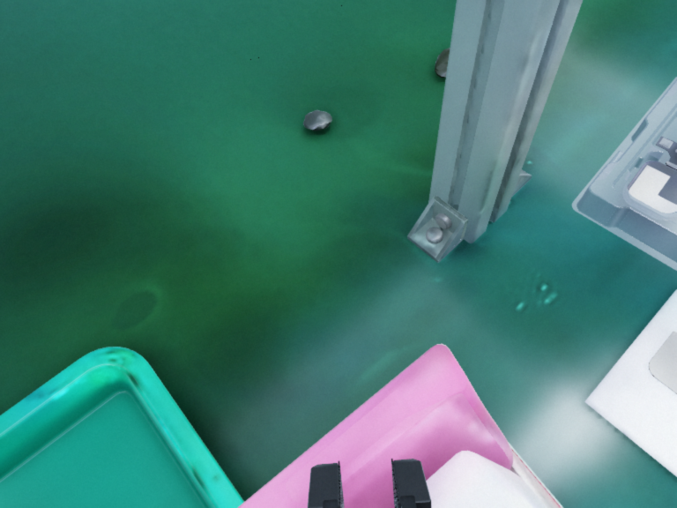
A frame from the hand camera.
From the tips of the fingers, how far is it to the grey metal post at 527,43? Use a full sentence.
The grey metal post at 527,43 is located 18.9 cm from the end effector's fingertips.
Sideways move to line up with the white backing sheet at 654,401, please. Use a full sentence.
I need to move sideways to line up with the white backing sheet at 654,401, and the move is 18.1 cm to the right.
Which direction, left or right, aligns the end effector with the spot at 502,280? Use a full sentence.
To grasp the spot at 502,280, the jaws have to slide right.
If I wanted my jaws lined up with the spot at 199,263, how far would I slide sideways? Use a full sentence.
Measured sideways from the fingers, the position of the spot at 199,263 is 10.6 cm to the left.
What is the remaining forward travel for the fingers to reach the white backing sheet at 654,401? Use a full sentence.
Along where the gripper points, the separation between its tips and the white backing sheet at 654,401 is 13.7 cm.
Suppose you drive the end effector forward by 49 cm. Would you still come up short of the spot at 352,227? Answer yes or no.
no
